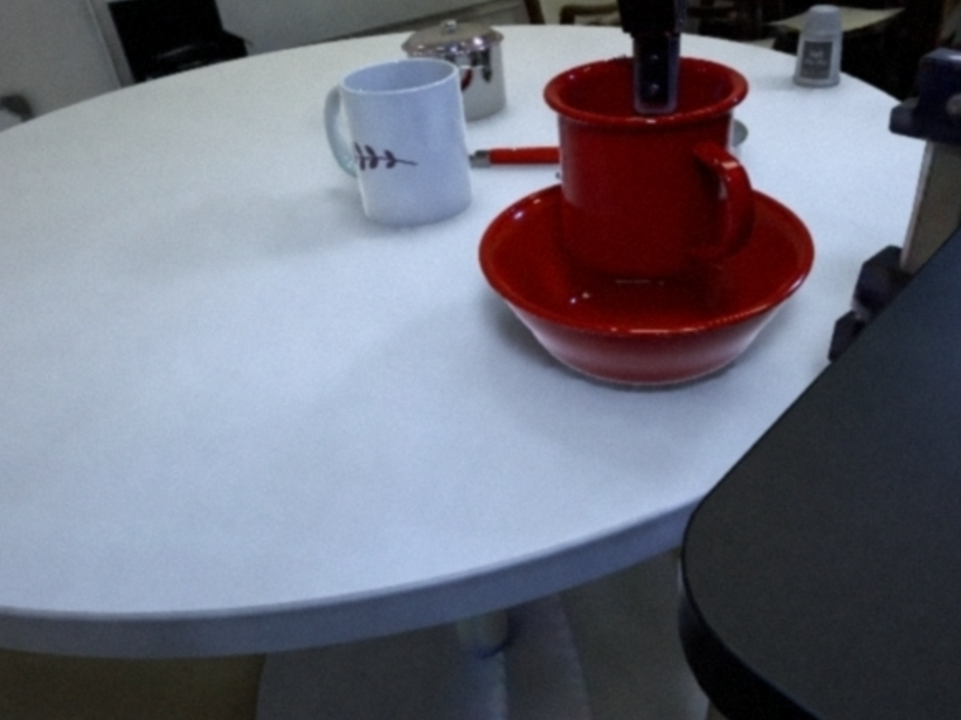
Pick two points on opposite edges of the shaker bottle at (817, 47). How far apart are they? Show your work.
True size ≈ 7.7 cm
Edge pixels: (815, 88), (820, 5)
Size in the image = sqrt((820 - 815)^2 + (88 - 5)^2) = 83 px
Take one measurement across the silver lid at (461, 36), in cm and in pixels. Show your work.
True size ≈ 8.7 cm
Edge pixels: (404, 41), (497, 33)
Size in the image = sqrt((497 - 404)^2 + (41 - 33)^2) = 93 px
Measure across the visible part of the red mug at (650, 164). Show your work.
True size ≈ 8.1 cm
Edge pixels: (561, 170), (737, 160)
Size in the image = sqrt((737 - 561)^2 + (170 - 160)^2) = 176 px
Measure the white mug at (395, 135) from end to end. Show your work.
True size ≈ 12.5 cm
Edge pixels: (386, 61), (407, 227)
Size in the image = sqrt((407 - 386)^2 + (227 - 61)^2) = 167 px
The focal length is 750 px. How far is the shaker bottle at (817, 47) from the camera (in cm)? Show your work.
Depth = focal length * true size / size in the image = 750 * 7.7 / 83 = 69.6 cm
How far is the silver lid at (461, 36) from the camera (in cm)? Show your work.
Depth = focal length * true size / size in the image = 750 * 8.7 / 93 = 70.2 cm
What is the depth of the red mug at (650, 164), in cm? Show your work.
Depth = focal length * true size / size in the image = 750 * 8.1 / 176 = 34.5 cm
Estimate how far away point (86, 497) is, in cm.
32.1
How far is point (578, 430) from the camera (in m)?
0.34
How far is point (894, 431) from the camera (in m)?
0.17
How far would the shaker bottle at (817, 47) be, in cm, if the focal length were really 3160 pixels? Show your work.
Depth = focal length * true size / size in the image = 3160 * 7.7 / 83 = 293.2 cm
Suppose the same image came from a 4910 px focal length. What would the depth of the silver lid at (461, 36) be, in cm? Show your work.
Depth = focal length * true size / size in the image = 4910 * 8.7 / 93 = 459.3 cm
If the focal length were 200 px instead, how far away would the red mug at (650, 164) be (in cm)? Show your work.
Depth = focal length * true size / size in the image = 200 * 8.1 / 176 = 9.2 cm
